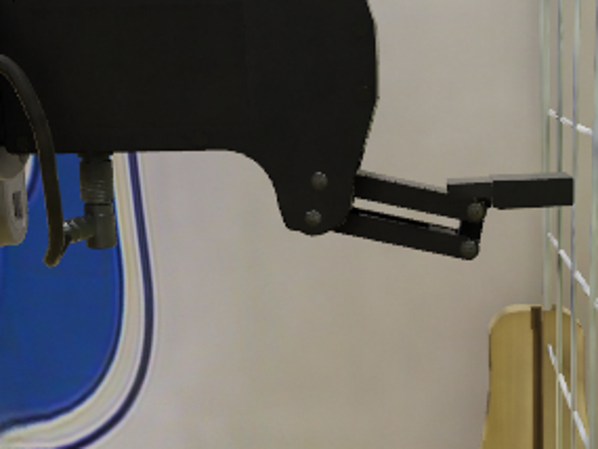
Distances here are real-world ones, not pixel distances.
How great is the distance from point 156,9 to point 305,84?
4.1 cm

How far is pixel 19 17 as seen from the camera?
0.316m

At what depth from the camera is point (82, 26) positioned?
315mm

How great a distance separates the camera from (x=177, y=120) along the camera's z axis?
31.5cm

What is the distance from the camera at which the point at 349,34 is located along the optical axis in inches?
12.15

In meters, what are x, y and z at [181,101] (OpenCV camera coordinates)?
(-0.030, -0.031, 0.315)

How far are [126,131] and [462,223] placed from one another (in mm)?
90

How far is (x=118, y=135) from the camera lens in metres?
0.318

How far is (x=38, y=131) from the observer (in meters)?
0.280

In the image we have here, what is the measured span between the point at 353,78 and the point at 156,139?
0.053 meters

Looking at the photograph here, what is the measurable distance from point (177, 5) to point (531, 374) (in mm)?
256

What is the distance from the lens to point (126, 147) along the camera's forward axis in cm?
31.8

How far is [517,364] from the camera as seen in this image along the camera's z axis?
49.9cm

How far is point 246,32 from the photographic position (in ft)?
1.021

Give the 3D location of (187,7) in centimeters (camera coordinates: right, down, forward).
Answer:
(-2.7, -5.4, 31.1)

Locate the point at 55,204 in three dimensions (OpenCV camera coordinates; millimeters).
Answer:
(-56, -4, 288)

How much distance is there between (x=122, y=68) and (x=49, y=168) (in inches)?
1.71
